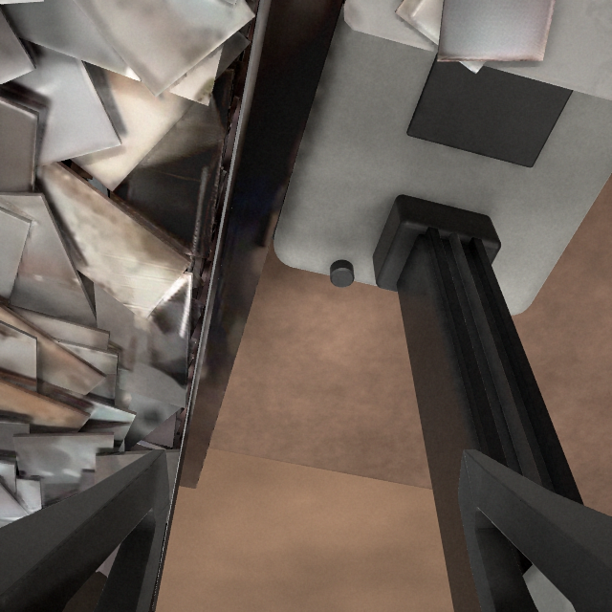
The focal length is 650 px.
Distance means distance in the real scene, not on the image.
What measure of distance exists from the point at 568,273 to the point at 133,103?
3.820 ft

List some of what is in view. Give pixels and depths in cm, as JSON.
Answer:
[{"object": "flat metal plate", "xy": [163, 358], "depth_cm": 43.3}]

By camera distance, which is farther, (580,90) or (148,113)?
(580,90)

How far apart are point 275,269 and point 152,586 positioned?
118.6 centimetres

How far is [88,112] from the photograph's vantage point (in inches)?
12.95

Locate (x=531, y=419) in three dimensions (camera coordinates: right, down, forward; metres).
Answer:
(0.237, 0.119, 0.680)

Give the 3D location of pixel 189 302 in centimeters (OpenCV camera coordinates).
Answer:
(-7.1, -0.2, 39.6)

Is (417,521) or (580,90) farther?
(417,521)

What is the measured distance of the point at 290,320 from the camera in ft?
4.593

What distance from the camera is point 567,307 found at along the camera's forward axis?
137.3 cm

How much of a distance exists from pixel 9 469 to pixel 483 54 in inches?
16.80

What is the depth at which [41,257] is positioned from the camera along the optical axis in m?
0.391

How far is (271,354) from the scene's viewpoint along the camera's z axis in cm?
146.1

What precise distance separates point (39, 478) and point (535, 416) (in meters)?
0.477

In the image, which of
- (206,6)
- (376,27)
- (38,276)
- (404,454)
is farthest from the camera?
(404,454)

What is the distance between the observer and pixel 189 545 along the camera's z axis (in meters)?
1.944

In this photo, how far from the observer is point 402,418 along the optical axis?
5.218 ft

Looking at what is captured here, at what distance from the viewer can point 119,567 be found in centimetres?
13.2
